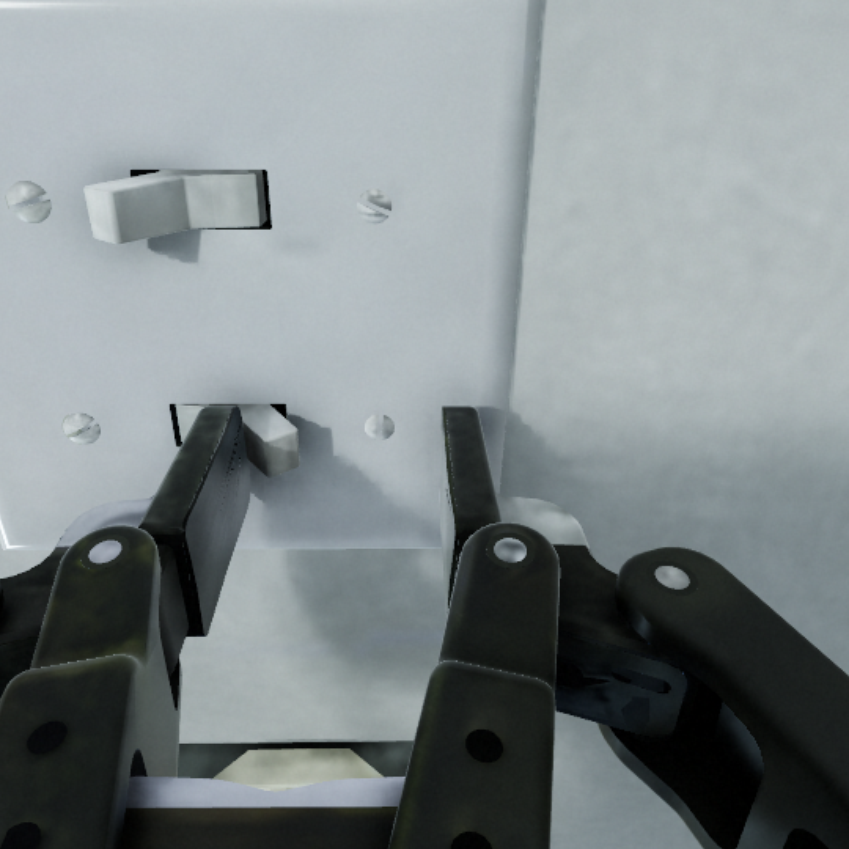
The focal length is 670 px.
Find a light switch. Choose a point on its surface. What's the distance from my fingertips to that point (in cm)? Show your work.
Where the fingertips would meet: at (342, 442), depth: about 13.2 cm
Light switch: at (159, 194), depth: about 10.9 cm
Ahead = object depth - fingertip depth = 10.9 - 13.2 = -2.3 cm
Right of the fingertips: about -2.8 cm
Down from the fingertips: about -4.3 cm
Straight-line distance = sqrt(ahead^2 + right^2 + down^2) = sqrt((-2.3)^2 + (-2.8)^2 + (-4.3)^2) = 5.6 cm
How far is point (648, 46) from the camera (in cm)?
11.1
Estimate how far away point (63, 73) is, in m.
0.11
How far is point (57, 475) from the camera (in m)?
0.14
